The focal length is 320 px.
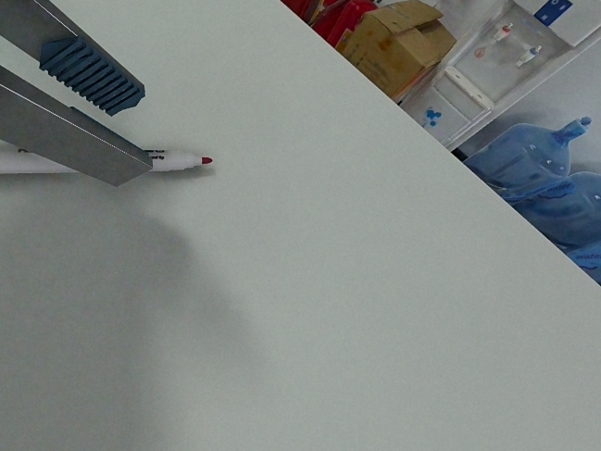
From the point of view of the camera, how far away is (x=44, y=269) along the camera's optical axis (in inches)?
5.28

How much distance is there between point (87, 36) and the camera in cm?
12.3

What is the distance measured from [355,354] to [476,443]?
0.261 feet

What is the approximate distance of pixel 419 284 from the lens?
23.1cm

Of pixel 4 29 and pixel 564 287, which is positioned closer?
pixel 4 29

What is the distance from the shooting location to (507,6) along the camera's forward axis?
1044 millimetres

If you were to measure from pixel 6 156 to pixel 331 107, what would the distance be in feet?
0.763

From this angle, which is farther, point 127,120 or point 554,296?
point 554,296

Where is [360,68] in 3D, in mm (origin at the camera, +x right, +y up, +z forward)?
(227, 638, 1271)

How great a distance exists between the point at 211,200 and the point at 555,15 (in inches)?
49.03

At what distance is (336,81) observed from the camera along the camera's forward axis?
29.9cm

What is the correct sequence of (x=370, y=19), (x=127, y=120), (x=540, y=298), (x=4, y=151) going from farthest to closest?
(x=370, y=19), (x=540, y=298), (x=127, y=120), (x=4, y=151)

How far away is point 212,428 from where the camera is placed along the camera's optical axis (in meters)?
0.143

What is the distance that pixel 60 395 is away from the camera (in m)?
0.122

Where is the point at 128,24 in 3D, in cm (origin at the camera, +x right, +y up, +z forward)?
(-13.5, 15.7, 21.7)

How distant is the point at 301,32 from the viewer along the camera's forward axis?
0.312m

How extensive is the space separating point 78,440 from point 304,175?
183 millimetres
